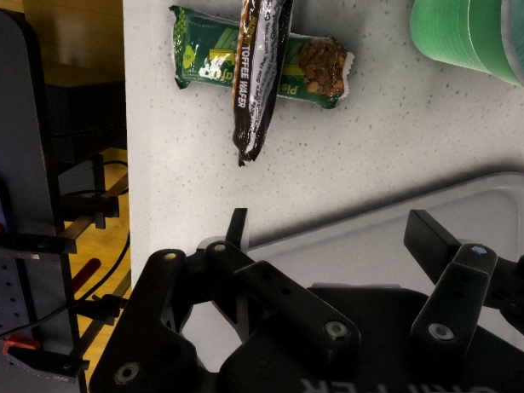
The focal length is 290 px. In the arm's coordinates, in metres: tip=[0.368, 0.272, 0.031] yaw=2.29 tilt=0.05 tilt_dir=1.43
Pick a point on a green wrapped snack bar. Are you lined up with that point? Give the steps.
Green wrapped snack bar: pixel (210, 49)
Where the gripper would land: (303, 164)
Error right in the picture ≈ -0.070 m
Error up in the picture ≈ 0.090 m
Picture right, in the arm's axes = (cos(yaw), sin(yaw)) = (cos(2.29), sin(2.29)) = (-0.659, 0.752)
Picture up, in the arm's axes = (-sin(yaw), cos(yaw)) = (-0.752, -0.659)
Move = error right × picture right + error up × picture up = -0.070 × (-0.659, 0.752) + 0.090 × (-0.752, -0.659) = (-0.022, -0.112) m
Target = tip + move = (0.368, 0.272) + (-0.022, -0.112) = (0.346, 0.160) m
Distance to move = √((-0.022)² + (-0.112)²) = 0.114 m
Lined up (within 0.02 m)? 0.114 ≥ 0.02, so no
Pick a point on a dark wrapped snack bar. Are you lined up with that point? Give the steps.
Dark wrapped snack bar: pixel (256, 30)
Where the gripper would land: (303, 164)
Error right in the picture ≈ -0.038 m
Error up in the picture ≈ 0.099 m
Picture right, in the arm's axes = (cos(yaw), sin(yaw)) = (cos(2.29), sin(2.29)) = (-0.659, 0.752)
Picture up, in the arm's axes = (-sin(yaw), cos(yaw)) = (-0.752, -0.659)
Move = error right × picture right + error up × picture up = -0.038 × (-0.659, 0.752) + 0.099 × (-0.752, -0.659) = (-0.049, -0.094) m
Target = tip + move = (0.368, 0.272) + (-0.049, -0.094) = (0.319, 0.178) m
Distance to move = √((-0.049)² + (-0.094)²) = 0.106 m
Lined up (within 0.02 m)? 0.106 ≥ 0.02, so no
